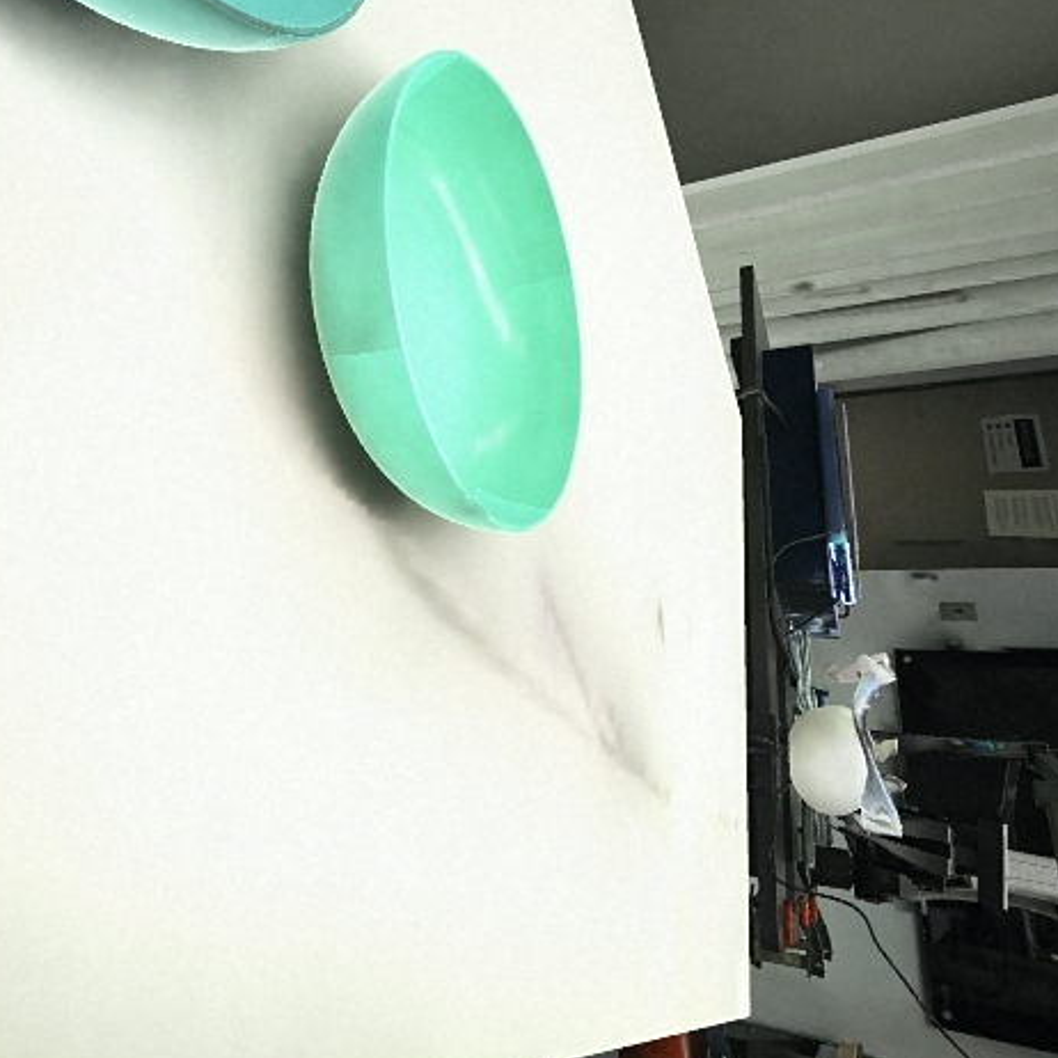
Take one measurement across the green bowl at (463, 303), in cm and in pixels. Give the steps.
Real size ≈ 12.5 cm
Edges: (402, 66), (486, 531)
Apparent size = √((486 − 402)² + (531 − 66)²) = 473 px
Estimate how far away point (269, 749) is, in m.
0.191
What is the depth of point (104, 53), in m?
0.163
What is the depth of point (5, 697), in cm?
13.4
